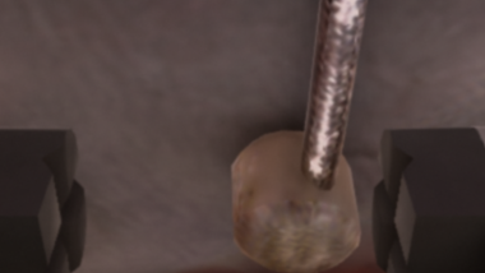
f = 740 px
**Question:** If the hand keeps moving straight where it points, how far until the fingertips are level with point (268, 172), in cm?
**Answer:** 0.6 cm

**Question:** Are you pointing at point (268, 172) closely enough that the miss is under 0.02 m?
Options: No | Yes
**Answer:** Yes

